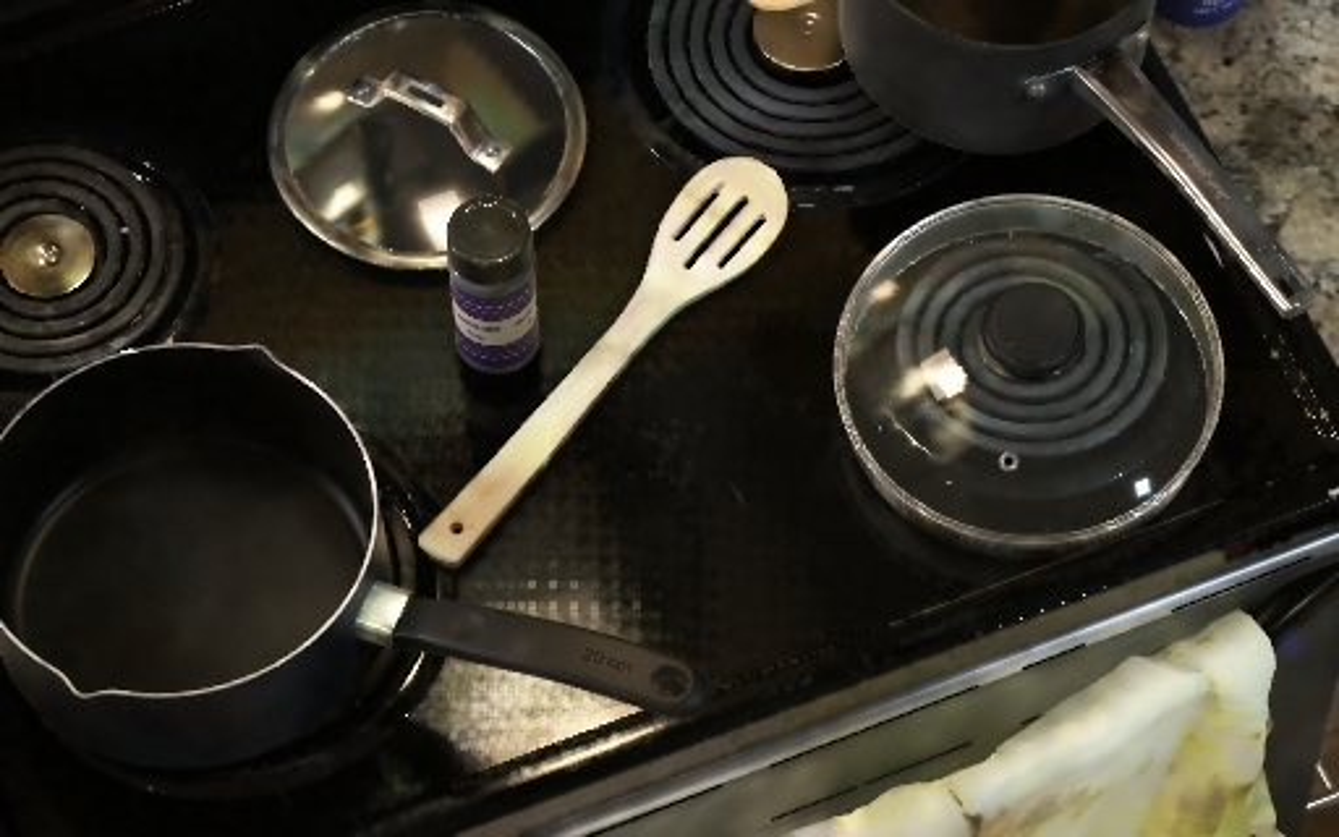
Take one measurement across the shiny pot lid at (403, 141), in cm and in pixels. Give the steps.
Actual span: about 17.7 cm
Edges: (280, 194), (569, 71)
Apparent span = sqrt((569 - 280)^2 + (194 - 71)^2) = 314 px
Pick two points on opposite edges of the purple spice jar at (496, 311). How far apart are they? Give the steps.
Actual span: about 4.3 cm
Edges: (455, 316), (535, 308)
Apparent span = sqrt((535 - 455)^2 + (316 - 308)^2) = 80 px
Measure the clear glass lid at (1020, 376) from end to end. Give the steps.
Actual span: about 20.4 cm
Edges: (834, 376), (1223, 376)
Apparent span = 1223 - 834 = 389 px
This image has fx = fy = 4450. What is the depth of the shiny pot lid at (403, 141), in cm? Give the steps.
Depth = focal length * actual span / apparent span = 4450 * 17.7 / 314 = 250.8 cm
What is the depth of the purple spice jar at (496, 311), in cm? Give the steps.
Depth = focal length * actual span / apparent span = 4450 * 4.3 / 80 = 239.2 cm
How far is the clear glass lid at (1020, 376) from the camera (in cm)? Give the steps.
Depth = focal length * actual span / apparent span = 4450 * 20.4 / 389 = 233.4 cm
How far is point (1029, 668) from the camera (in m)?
2.358
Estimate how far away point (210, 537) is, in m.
2.333
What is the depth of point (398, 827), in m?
2.257
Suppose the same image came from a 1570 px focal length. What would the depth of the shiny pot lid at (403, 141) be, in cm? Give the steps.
Depth = focal length * actual span / apparent span = 1570 * 17.7 / 314 = 88.5 cm
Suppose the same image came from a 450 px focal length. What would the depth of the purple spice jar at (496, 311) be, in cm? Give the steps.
Depth = focal length * actual span / apparent span = 450 * 4.3 / 80 = 24.2 cm
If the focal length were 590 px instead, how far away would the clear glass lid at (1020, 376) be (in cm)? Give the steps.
Depth = focal length * actual span / apparent span = 590 * 20.4 / 389 = 30.9 cm
